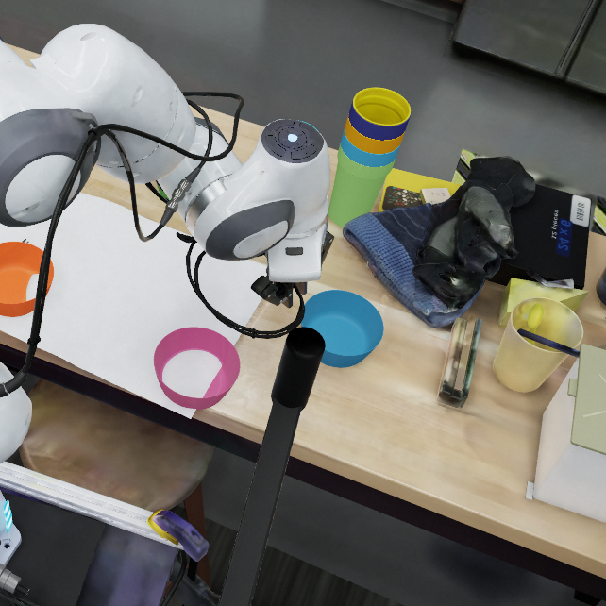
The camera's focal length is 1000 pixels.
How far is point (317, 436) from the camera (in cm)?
136.6
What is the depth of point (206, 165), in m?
1.139
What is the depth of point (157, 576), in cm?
127.6
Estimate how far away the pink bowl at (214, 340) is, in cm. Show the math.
Actual size ≈ 12.0 cm
Edge pixels: (165, 395), (224, 336)
Size in the image = sqrt((224 - 165)^2 + (395 - 336)^2) = 83 px
Distance from the camera = focal length * actual size / size in the image = 1000 * 12.0 / 83 = 144.6 cm
